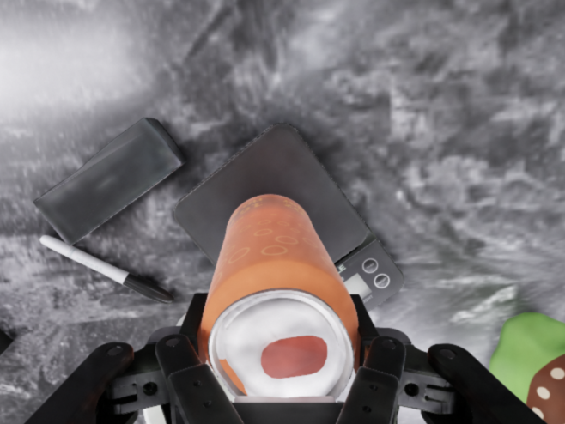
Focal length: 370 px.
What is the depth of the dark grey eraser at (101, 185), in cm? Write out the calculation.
Actual size ~ 12.8 cm
Edges: (50, 224), (169, 135)
Apparent size = sqrt((169 - 50)**2 + (224 - 135)**2) = 149 px
Depth = focal length * actual size / apparent size = 370 * 12.8 / 149 = 31.8 cm
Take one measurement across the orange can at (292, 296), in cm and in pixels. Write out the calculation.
Actual size ~ 5.6 cm
Edges: (207, 295), (351, 297)
Apparent size = sqrt((351 - 207)**2 + (297 - 295)**2) = 144 px
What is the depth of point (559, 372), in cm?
30.4
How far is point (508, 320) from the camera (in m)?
0.362
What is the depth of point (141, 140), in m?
0.297
